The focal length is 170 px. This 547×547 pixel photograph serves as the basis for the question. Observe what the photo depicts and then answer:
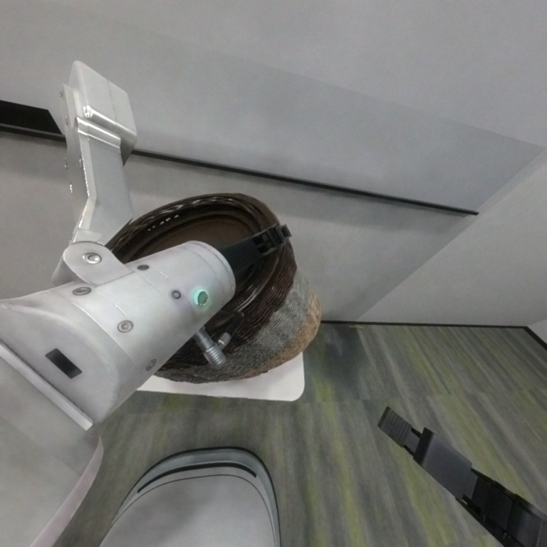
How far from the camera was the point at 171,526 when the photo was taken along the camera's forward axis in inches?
15.51

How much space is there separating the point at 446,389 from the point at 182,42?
2.017 meters

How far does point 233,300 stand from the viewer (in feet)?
0.669

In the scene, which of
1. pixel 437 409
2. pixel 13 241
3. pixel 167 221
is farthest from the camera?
pixel 437 409

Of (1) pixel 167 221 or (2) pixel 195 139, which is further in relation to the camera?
(2) pixel 195 139

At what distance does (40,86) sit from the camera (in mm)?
354

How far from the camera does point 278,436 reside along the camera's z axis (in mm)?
835

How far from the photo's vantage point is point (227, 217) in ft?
1.123

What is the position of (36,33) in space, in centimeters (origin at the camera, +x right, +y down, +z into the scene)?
(-43.6, -44.3, 30.7)

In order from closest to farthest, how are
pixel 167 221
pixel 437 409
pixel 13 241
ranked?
pixel 167 221, pixel 13 241, pixel 437 409

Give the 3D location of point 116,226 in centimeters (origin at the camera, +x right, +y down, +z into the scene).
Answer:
(-8.2, -2.4, 8.7)

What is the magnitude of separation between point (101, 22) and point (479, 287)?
188.4 cm

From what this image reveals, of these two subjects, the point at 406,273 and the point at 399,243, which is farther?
the point at 406,273

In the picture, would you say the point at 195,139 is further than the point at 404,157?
No

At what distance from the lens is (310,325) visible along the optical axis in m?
0.402

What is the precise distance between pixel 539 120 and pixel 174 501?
55.63 inches

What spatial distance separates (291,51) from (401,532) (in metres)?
1.671

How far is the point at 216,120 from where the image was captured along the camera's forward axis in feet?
1.344

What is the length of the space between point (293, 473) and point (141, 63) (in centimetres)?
145.1

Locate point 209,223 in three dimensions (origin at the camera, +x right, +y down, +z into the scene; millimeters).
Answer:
(-133, -104, 344)

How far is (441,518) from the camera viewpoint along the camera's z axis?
2.468 feet

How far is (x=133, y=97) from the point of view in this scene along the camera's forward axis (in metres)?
0.374

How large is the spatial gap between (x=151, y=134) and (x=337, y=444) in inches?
57.06
